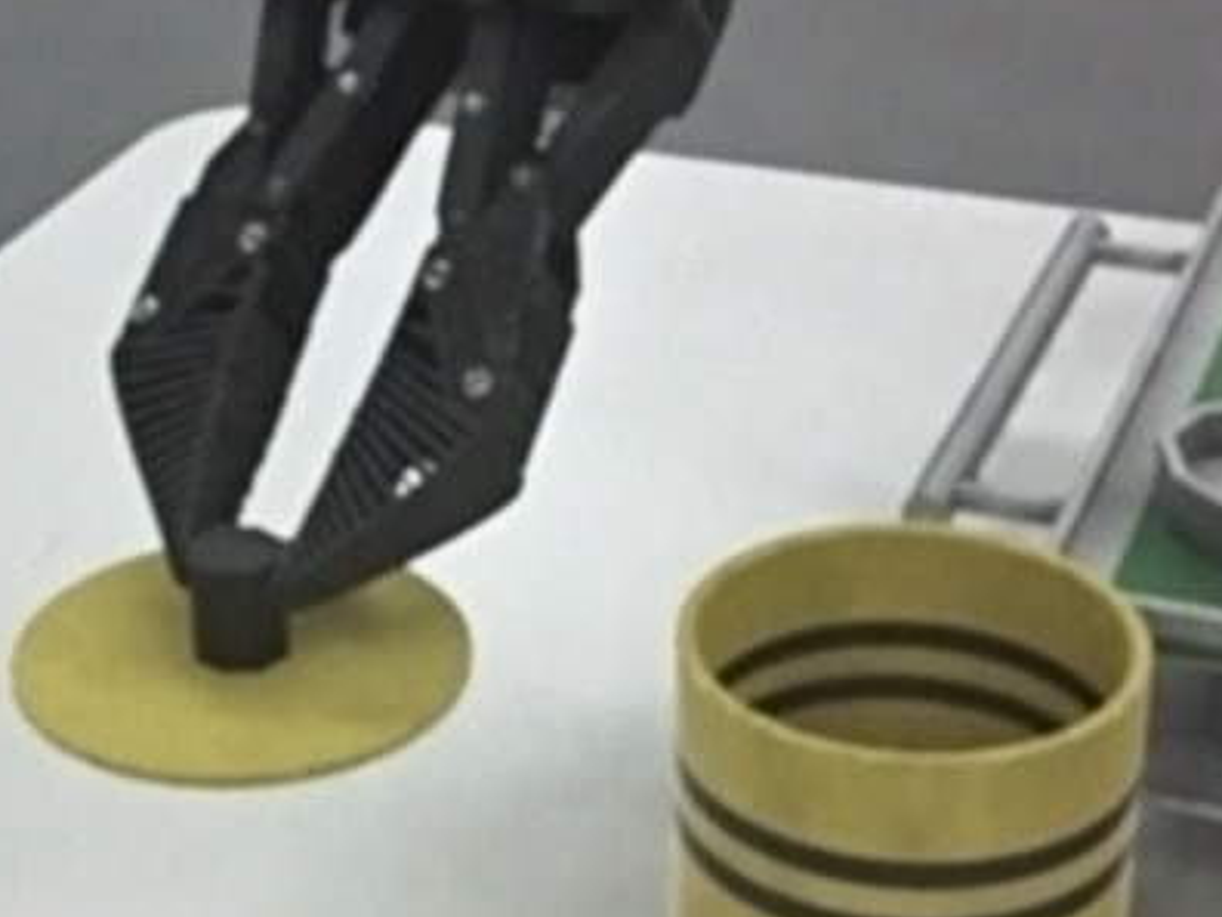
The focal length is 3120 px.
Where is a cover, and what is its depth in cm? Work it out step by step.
Position in the image: (344, 674)
Edge pixels: (12, 657), (474, 657)
Size in the image = 474 - 12 = 462 px
Physical size: about 8.8 cm
Distance = focal length * physical size / size in the image = 3120 * 8.8 / 462 = 59.4 cm
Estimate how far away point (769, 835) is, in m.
0.540
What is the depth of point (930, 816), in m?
0.526
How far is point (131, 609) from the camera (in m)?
0.608
